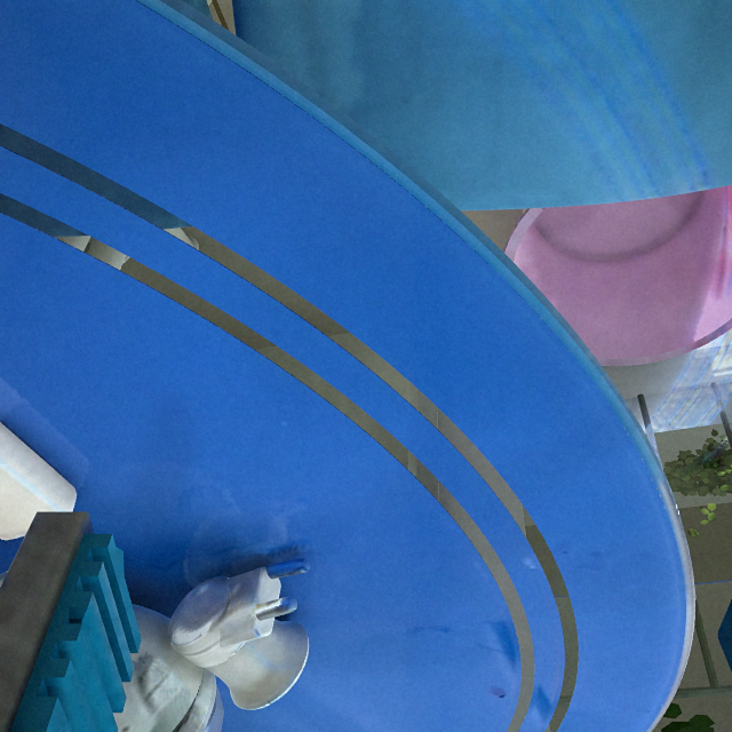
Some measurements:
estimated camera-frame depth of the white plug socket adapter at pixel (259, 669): 0.338 m.
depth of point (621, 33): 0.467 m.
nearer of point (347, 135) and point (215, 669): Point (347, 135).
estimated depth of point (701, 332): 1.039 m.
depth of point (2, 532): 0.303 m.
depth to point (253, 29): 0.484 m.
